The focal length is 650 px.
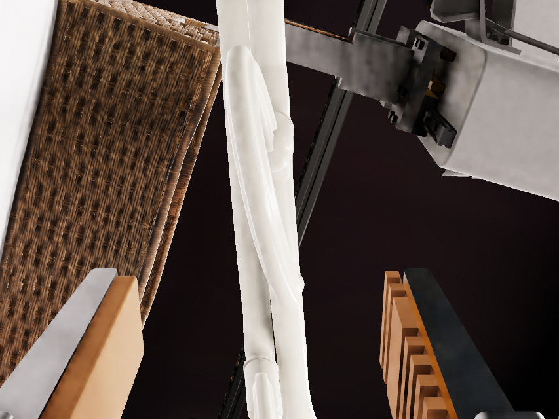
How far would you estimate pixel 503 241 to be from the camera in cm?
160.7

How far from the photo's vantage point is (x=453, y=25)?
1.457m

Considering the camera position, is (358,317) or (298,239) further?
(358,317)

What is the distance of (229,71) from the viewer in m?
0.137

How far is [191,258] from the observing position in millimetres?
1629

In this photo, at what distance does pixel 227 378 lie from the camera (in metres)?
1.752

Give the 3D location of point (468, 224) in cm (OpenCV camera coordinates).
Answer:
(46.0, 3.6, 158.3)

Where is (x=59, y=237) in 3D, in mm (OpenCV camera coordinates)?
(-184, 23, 547)

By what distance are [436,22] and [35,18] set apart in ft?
3.779

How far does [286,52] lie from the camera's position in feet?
0.932

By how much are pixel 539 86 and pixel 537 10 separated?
37.2 cm

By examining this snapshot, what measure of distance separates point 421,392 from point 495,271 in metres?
1.670

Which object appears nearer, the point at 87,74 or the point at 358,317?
the point at 87,74

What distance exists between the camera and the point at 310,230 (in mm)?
1611

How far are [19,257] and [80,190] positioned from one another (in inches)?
3.10

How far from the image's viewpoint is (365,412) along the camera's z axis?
70.54 inches

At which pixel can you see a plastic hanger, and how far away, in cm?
(267, 137), 17.7 cm

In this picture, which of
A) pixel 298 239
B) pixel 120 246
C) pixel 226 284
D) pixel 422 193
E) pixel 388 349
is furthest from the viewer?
pixel 226 284
